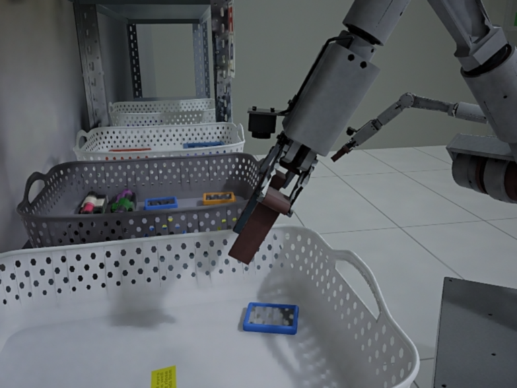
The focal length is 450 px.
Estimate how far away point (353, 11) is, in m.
0.36
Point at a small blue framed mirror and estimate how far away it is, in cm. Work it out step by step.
Location: (281, 322)
Edges: (245, 316), (298, 320)
Apparent size = √((298 - 245)² + (320 - 316)²) = 53 px
True size ≈ 5.3 cm
Depth = focal length × true size / apparent size = 450 × 5.3 / 53 = 45.0 cm
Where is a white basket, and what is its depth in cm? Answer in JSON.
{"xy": [167, 322], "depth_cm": 45.0}
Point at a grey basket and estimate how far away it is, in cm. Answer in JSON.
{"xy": [187, 195], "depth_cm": 80.5}
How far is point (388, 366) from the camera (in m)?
0.32
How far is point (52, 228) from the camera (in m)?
0.54
